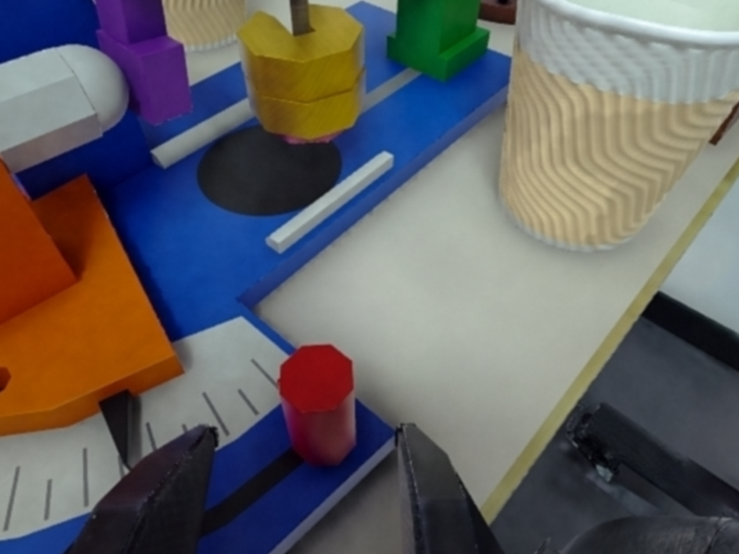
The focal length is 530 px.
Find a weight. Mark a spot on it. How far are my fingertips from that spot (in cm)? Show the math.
Where the fingertips would meet: at (317, 425), depth ≈ 9.9 cm
Weight: at (300, 74), depth ≈ 15.2 cm
Forward = object depth - fingertip depth = 15.2 - 9.9 = 5.3 cm
Right of the fingertips ≈ -1.0 cm
Down from the fingertips ≈ -8.1 cm
Distance = √(forward² + right² + down²) = √(5.3² + (-1.0)² + (-8.1)²) = 9.7 cm
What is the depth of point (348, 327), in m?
0.166
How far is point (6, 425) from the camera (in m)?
0.125
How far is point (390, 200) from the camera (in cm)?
20.5
